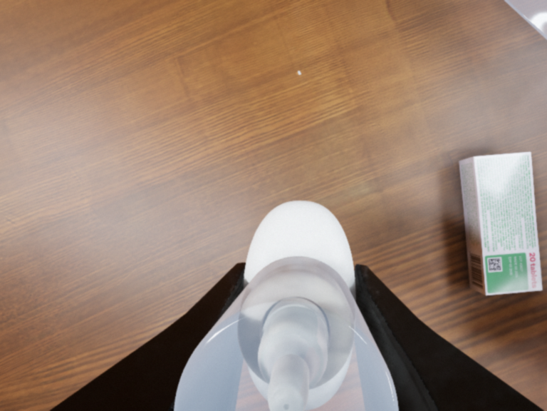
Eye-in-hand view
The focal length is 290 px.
Which way is the white box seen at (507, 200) from the fingertips, left or right, and how far?
[a] right: 17.4 cm
[b] left: 17.4 cm
[a] right: 17.4 cm
After going 30 cm forward, am I still short of the white box?
[a] Yes
[b] No
[b] No
